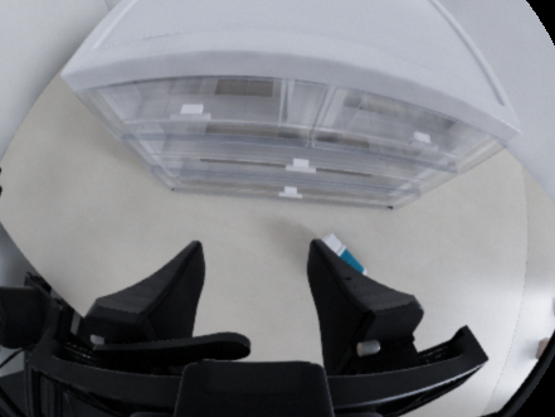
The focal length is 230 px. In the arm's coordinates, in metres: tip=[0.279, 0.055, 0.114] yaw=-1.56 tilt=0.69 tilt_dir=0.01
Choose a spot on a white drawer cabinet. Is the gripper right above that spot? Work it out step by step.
White drawer cabinet: at (336, 74)
Where the gripper would land: (256, 261)
Gap right in the picture: about 0.041 m
Gap up in the picture: about 0.084 m
Picture right, in the arm's axes = (cos(yaw), sin(yaw)) = (cos(-1.56), sin(-1.56)) = (0.011, -1.000)
Picture up, in the arm's axes = (-sin(yaw), cos(yaw)) = (1.000, 0.011)
Move = gap right * picture right + gap up * picture up = 0.041 * (0.011, -1.000) + 0.084 * (1.000, 0.011) = (0.084, -0.040) m
Goal = tip + move = (0.279, 0.055) + (0.084, -0.040) = (0.363, 0.015) m
Distance to move = sqrt(0.084^2 + (-0.040)^2) = 0.093 m
Lined up (within 0.02 m)? 0.093 >= 0.02, so no
